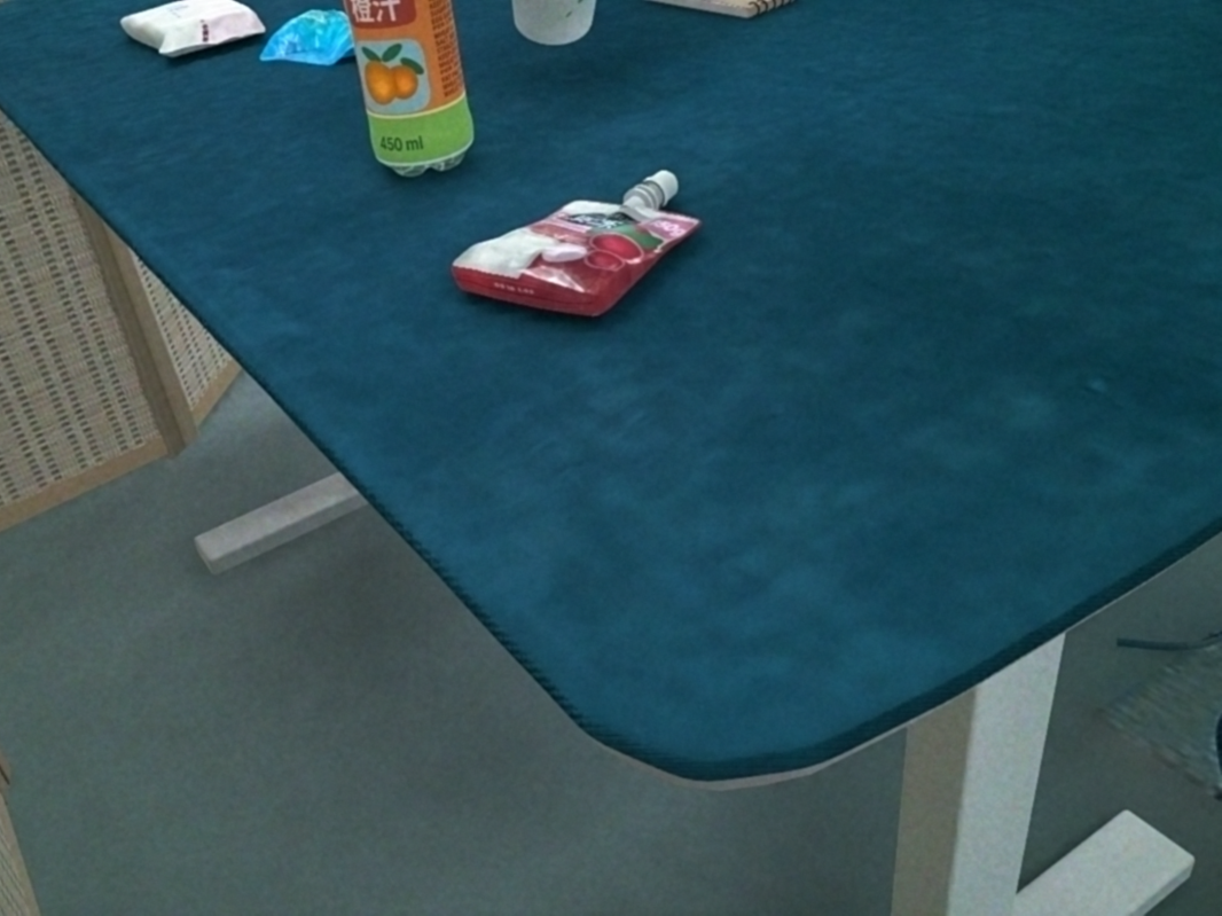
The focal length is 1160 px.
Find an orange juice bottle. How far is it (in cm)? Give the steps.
Location: (402, 59)
Edges: (363, 90), (461, 71)
Apparent span = √((461 − 363)² + (90 − 71)²) = 100 px
Real span ≈ 6.0 cm
Distance from the camera = focal length × real span ÷ apparent span = 1160 × 6.0 ÷ 100 = 69.6 cm
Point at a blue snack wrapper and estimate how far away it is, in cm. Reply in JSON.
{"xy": [295, 44], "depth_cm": 99.1}
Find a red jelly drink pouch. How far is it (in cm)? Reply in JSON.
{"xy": [554, 249], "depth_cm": 54.1}
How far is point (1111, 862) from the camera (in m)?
1.049
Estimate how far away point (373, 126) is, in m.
0.704
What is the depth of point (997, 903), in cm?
85.9
